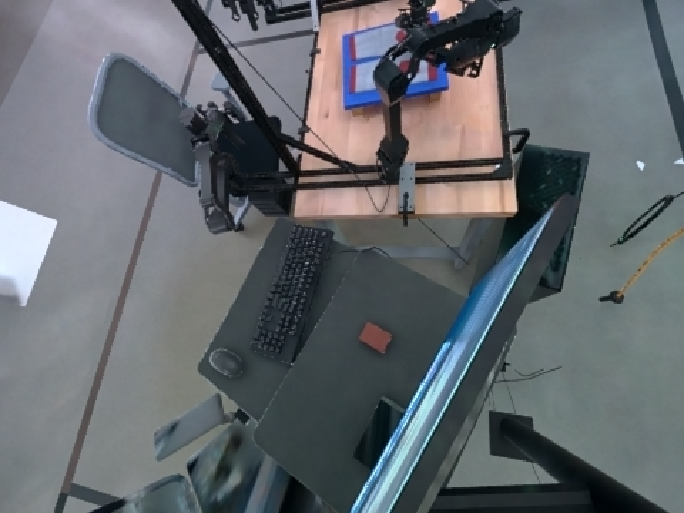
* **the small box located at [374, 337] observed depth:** 0.765 meters
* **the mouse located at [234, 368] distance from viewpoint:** 0.908 meters
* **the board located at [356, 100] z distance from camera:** 1.099 meters
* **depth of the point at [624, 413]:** 1.398 meters
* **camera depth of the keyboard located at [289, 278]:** 0.962 meters
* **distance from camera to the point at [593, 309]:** 1.542 meters
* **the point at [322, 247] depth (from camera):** 0.970 meters
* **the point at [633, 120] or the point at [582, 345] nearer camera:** The point at [582, 345]
